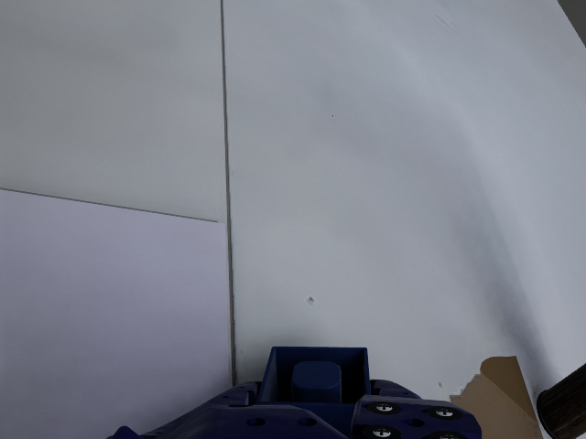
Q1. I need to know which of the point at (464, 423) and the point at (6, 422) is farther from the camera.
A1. The point at (6, 422).

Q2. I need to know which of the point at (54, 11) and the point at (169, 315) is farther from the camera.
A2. The point at (54, 11).

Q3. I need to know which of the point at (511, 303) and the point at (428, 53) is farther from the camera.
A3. The point at (428, 53).

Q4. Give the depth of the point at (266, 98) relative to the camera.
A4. 26.5 cm.

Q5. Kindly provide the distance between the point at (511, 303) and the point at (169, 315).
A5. 18.2 cm.

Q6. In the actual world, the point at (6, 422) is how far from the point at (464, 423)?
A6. 12.6 cm.

